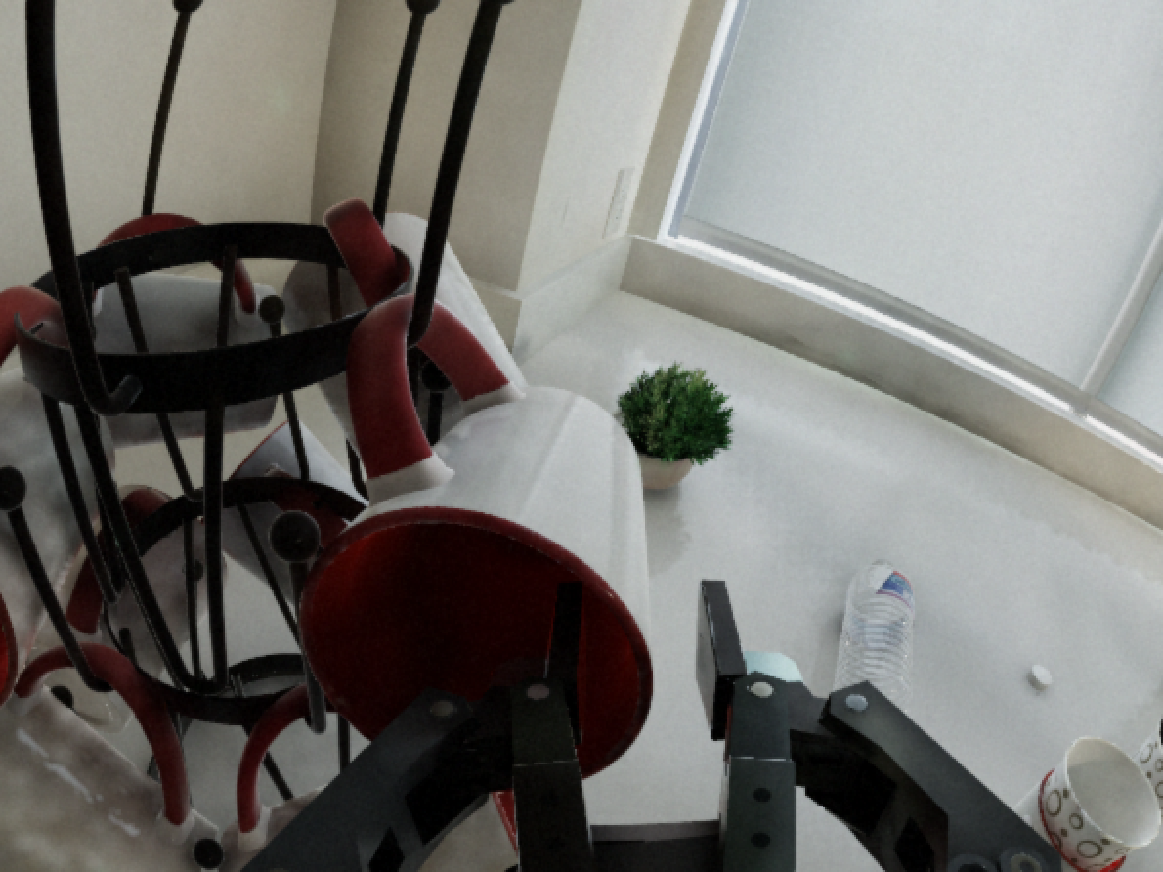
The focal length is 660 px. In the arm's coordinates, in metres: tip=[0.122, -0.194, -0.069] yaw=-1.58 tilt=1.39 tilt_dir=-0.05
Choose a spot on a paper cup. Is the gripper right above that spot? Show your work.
Paper cup: at (1126, 816)
Spot straight below the gripper: (616, 674)
Gap right in the image ≈ 0.386 m
Gap up in the image ≈ 0.004 m
Image right, in the arm's axes = (cos(yaw), sin(yaw)) = (cos(-1.58), sin(-1.58)) = (-0.009, -1.000)
Image up, in the arm's axes = (-sin(yaw), cos(yaw)) = (1.000, -0.009)
Move = gap right × image right + gap up × image up = 0.386 × (-0.009, -1.000) + 0.004 × (1.000, -0.009) = (0.001, -0.386) m
New position = tip + move = (0.122, -0.194) + (0.001, -0.386) = (0.123, -0.580) m
Distance to move = √(0.001² + (-0.386)²) = 0.386 m
Lined up (within 0.02 m)? 0.386 ≥ 0.02, so no
